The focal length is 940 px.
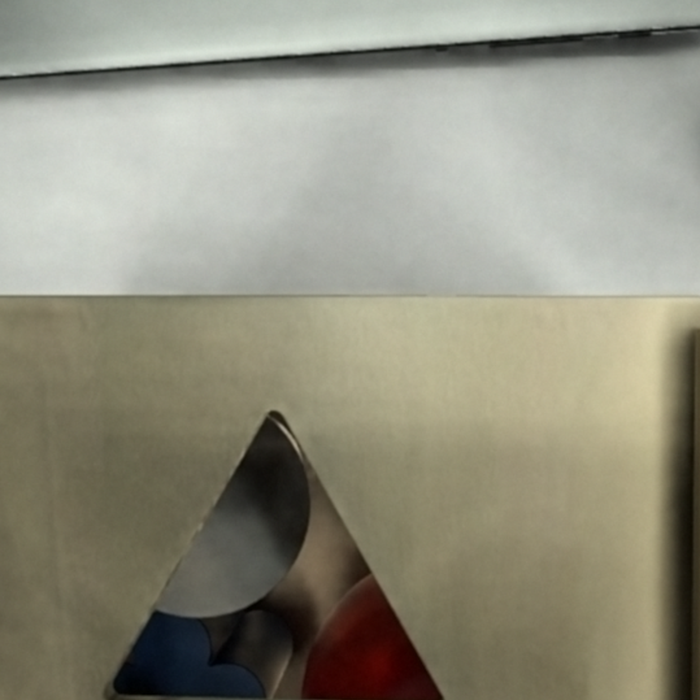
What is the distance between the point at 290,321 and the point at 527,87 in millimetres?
154

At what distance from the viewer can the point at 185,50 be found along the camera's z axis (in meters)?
0.25

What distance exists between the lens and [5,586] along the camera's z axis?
13.8 cm

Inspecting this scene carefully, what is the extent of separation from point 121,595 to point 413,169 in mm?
160

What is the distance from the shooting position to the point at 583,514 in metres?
0.13

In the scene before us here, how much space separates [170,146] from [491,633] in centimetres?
18.1

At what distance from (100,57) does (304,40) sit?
53 millimetres

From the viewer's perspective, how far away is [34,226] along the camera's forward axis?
27.2cm

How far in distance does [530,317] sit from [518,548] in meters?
0.03

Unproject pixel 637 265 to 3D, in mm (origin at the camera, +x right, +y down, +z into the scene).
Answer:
(80, -23, 257)

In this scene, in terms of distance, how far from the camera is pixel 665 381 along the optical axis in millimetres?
129

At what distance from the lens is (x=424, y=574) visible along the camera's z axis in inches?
5.22

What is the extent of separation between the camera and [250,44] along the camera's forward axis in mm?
245

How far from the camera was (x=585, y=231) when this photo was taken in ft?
0.85

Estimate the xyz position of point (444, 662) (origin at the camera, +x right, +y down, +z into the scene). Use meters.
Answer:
(0.014, 0.045, 0.133)

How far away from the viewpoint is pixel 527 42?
0.801 feet

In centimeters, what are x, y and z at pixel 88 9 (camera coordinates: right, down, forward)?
(-6.7, -8.8, 24.8)
